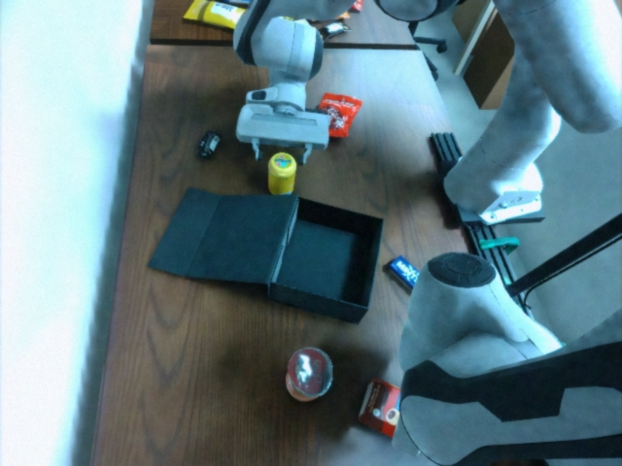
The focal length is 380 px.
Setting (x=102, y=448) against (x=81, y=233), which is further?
(x=81, y=233)

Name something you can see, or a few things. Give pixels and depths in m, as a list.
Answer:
- yellow round canister (283, 162): 0.783 m
- small black wrapped snack (202, 152): 0.877 m
- small blue box (403, 265): 0.774 m
- black box (316, 238): 0.805 m

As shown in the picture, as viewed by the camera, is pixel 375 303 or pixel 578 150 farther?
pixel 578 150

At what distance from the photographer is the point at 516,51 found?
64.1 cm

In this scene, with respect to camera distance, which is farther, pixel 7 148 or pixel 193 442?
pixel 193 442

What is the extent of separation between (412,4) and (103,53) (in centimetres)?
79.7

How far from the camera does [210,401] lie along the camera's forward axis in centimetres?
63.1

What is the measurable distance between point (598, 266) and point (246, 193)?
1.276 metres

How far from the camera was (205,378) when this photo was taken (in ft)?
2.128

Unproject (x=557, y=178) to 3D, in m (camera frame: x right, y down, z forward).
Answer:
(0.965, -0.215, 1.485)

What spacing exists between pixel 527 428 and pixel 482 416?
0.034 metres

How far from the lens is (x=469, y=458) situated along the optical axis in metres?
0.313

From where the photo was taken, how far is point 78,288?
711 millimetres

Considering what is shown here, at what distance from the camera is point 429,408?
0.331 metres

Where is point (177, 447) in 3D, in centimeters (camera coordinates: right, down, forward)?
(-20.9, 33.6, 59.4)

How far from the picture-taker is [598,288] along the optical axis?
1.347m

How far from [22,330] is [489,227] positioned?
0.884 m

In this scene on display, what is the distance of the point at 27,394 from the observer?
21.24 inches
